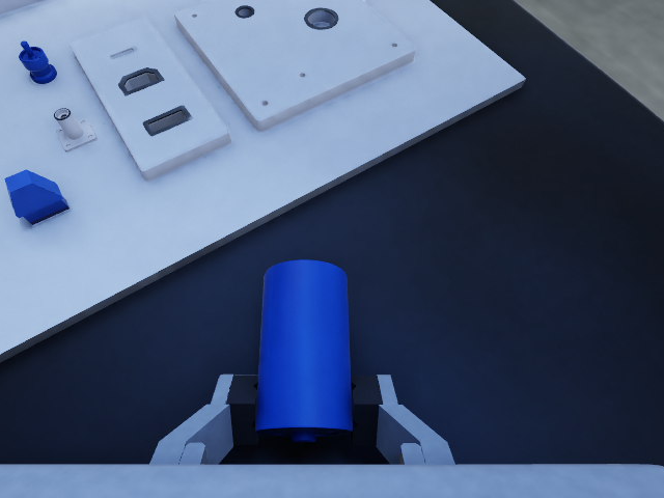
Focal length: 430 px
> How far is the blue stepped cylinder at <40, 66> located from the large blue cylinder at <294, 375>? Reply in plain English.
Roughly 237 mm in a straight line.
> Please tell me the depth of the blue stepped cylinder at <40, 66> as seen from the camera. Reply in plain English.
The depth is 243 mm.
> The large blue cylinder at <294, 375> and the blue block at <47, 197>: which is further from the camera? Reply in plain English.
Looks like the blue block.
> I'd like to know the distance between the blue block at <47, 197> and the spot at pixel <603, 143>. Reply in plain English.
roughly 296 mm
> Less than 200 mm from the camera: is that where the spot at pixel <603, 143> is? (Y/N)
N.
